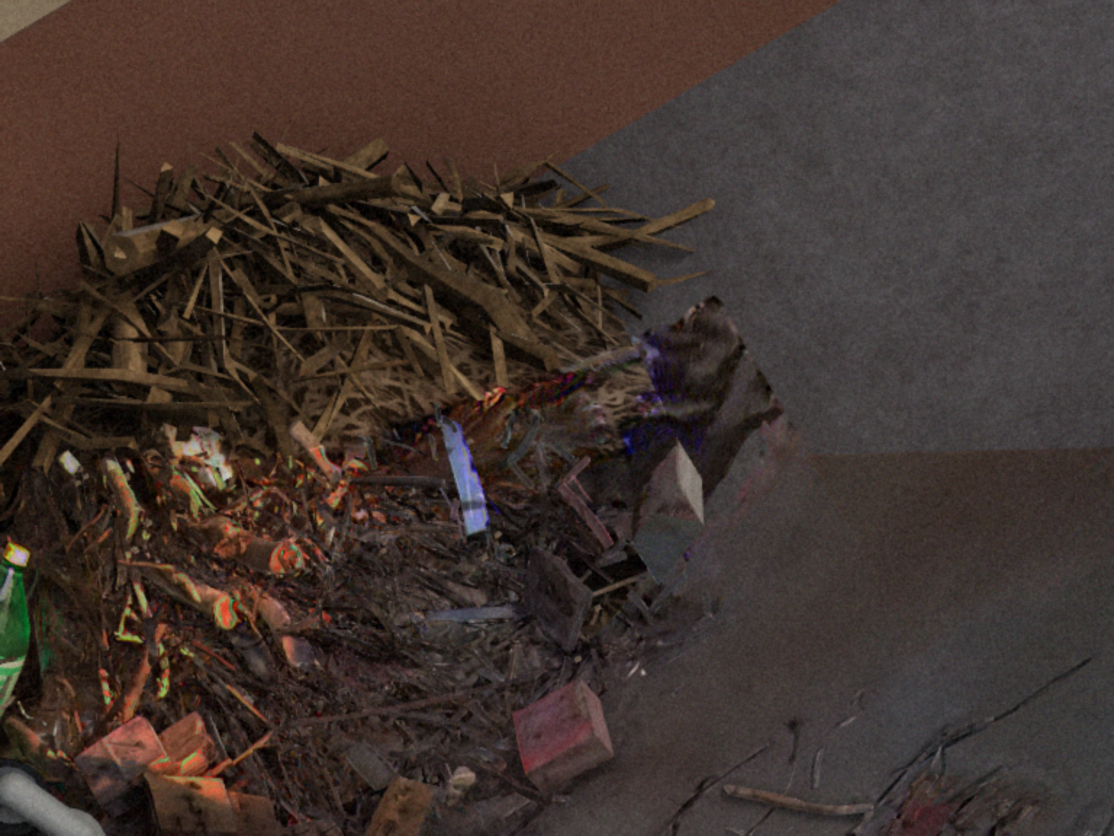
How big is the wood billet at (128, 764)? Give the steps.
Actual span ≈ 9.0 cm
Endpoints: (90, 788), (162, 745)
Span in pixels = √((162 - 90)² + (788 - 745)²) = 84 px
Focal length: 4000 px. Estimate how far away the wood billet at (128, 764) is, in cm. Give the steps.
Depth = focal length · actual span / span in pixels = 4000 · 9.0 / 84 = 428.6 cm
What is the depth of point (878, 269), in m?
4.73
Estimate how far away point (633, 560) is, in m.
4.50
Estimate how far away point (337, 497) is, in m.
4.57
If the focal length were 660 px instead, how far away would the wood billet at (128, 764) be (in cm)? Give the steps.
Depth = focal length · actual span / span in pixels = 660 · 9.0 / 84 = 70.7 cm
